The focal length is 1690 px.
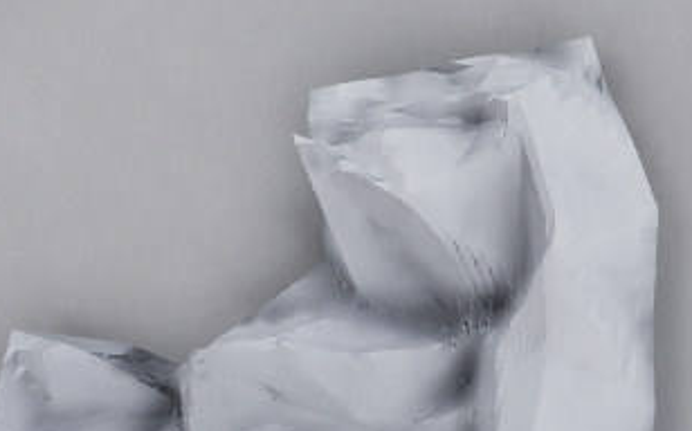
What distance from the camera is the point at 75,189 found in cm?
28.6

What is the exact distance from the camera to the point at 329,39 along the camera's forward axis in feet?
0.928

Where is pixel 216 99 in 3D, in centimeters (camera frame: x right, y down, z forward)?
(-2.1, -1.9, 28.4)

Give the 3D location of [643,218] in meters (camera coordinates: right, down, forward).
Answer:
(0.045, 0.000, 0.251)

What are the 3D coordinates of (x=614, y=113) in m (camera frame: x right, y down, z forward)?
(0.041, -0.016, 0.256)

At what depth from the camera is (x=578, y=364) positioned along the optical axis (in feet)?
0.812

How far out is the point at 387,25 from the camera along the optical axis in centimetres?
28.2

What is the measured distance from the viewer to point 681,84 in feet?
0.913

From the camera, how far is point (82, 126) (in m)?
0.286

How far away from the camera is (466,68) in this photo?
0.847ft

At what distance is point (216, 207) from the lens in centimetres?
28.4

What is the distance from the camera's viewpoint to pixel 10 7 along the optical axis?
0.940ft

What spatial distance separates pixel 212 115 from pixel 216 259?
0.024 m
